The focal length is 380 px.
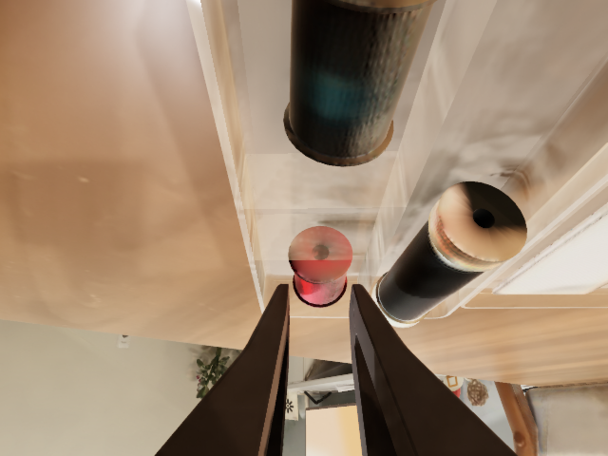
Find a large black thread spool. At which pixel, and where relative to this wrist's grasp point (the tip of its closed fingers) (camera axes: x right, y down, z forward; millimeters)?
(472, 231), offset (32, -21, -37)

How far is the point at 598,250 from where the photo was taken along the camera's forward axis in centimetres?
10.6

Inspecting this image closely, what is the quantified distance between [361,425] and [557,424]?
0.54m

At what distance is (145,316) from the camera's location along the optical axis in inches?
8.05

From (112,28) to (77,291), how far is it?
14.3cm

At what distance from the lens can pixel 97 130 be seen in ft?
0.26

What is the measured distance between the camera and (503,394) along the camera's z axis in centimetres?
53.6

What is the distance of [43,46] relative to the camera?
0.199 ft

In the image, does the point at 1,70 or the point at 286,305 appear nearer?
the point at 1,70

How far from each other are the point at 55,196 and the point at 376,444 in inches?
4.14

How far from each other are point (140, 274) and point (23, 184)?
0.06m

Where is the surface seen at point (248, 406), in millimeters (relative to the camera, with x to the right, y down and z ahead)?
(-10, 32, 67)

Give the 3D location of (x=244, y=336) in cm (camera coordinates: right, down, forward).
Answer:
(-3.9, 7.1, 24.8)

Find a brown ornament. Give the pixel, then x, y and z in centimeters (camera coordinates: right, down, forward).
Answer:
(479, 400), at (66.7, 65.6, 143.9)

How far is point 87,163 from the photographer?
0.286 feet

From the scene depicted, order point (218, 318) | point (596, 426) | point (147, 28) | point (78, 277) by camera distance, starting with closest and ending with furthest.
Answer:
1. point (147, 28)
2. point (78, 277)
3. point (218, 318)
4. point (596, 426)

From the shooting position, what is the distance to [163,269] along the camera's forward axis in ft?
0.47

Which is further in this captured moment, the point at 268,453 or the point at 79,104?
the point at 268,453

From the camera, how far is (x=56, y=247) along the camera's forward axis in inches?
5.00
